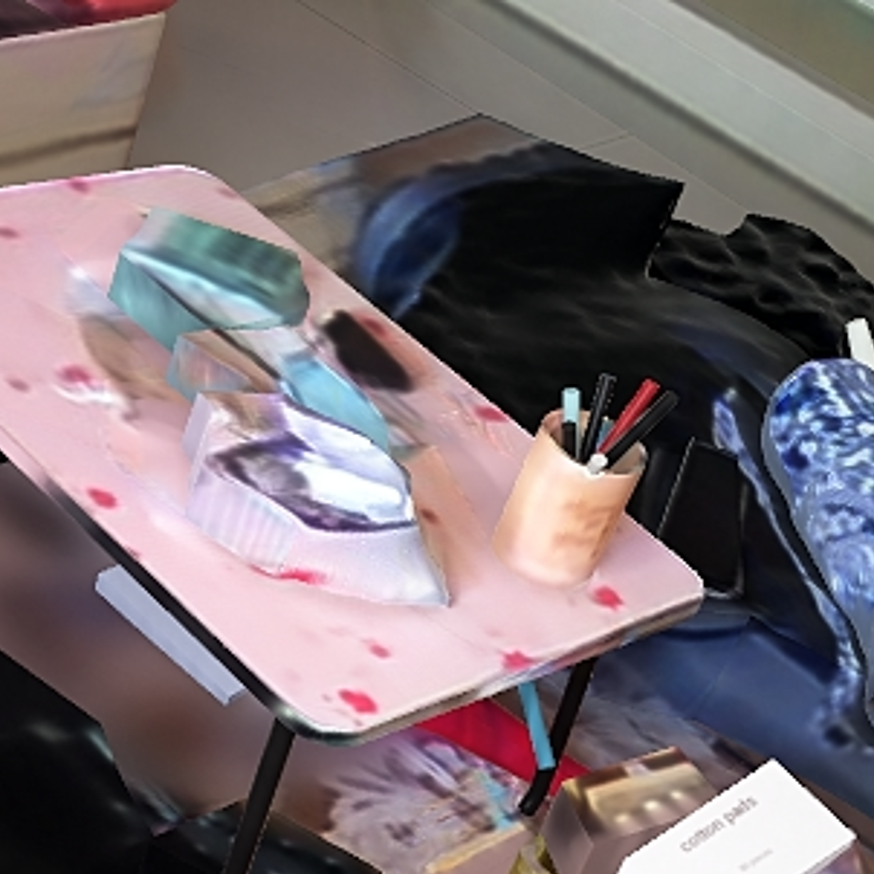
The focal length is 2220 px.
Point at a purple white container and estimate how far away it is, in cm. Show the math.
Position in the image: (334, 496)
Edge pixels: (182, 435), (436, 562)
Apparent span = sqrt((436 - 182)^2 + (562 - 435)^2) = 284 px
Real span ≈ 18.9 cm
Depth = focal length * real span / apparent span = 2220 * 18.9 / 284 = 147.7 cm
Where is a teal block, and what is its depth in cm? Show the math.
Position in the image: (209, 279)
Edge pixels: (116, 262), (303, 325)
Apparent span = sqrt((303 - 116)^2 + (325 - 262)^2) = 197 px
Real span ≈ 14.9 cm
Depth = focal length * real span / apparent span = 2220 * 14.9 / 197 = 167.9 cm
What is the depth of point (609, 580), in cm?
150.0
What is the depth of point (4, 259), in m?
1.610
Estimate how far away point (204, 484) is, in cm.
140.2
